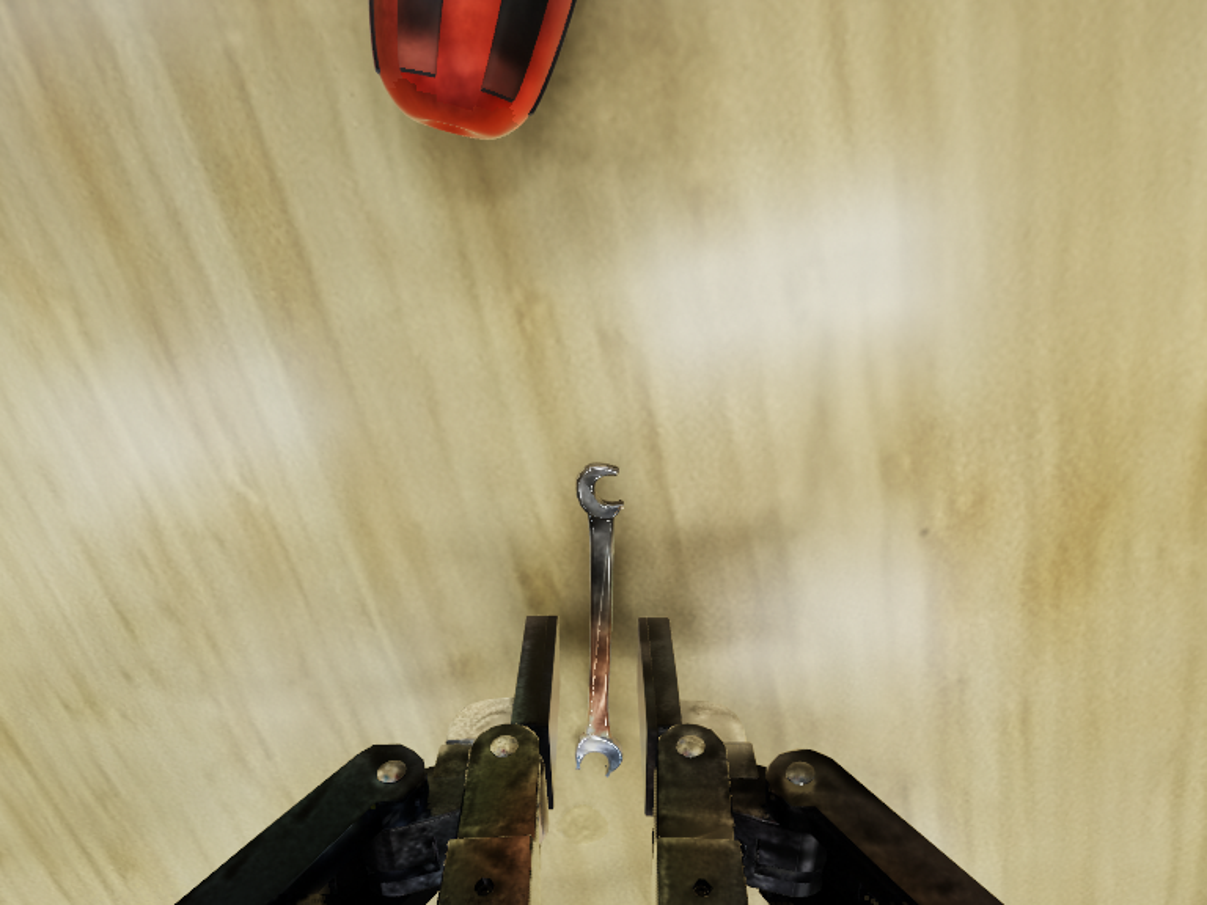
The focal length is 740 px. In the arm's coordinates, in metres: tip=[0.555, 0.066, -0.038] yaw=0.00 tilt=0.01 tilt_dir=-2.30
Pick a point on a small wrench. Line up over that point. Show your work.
Small wrench: pixel (604, 519)
Going straight down, the gripper lands at: (598, 639)
Offset right in the picture ≈ 0.001 m
Offset up in the picture ≈ 0.032 m
Picture right, in the arm's axes = (cos(yaw), sin(yaw)) = (cos(0.00), sin(0.00)) = (1.000, 0.000)
Picture up, in the arm's axes = (-sin(yaw), cos(yaw)) = (0.000, 1.000)
Move = offset right × picture right + offset up × picture up = 0.001 × (1.000, 0.000) + 0.032 × (0.000, 1.000) = (0.001, 0.032) m
Goal = tip + move = (0.555, 0.066) + (0.001, 0.032) = (0.556, 0.098) m
Distance to move = √(0.001² + 0.032²) = 0.032 m
Lined up to begin with (within 0.02 m)? 0.032 ≥ 0.02, so no
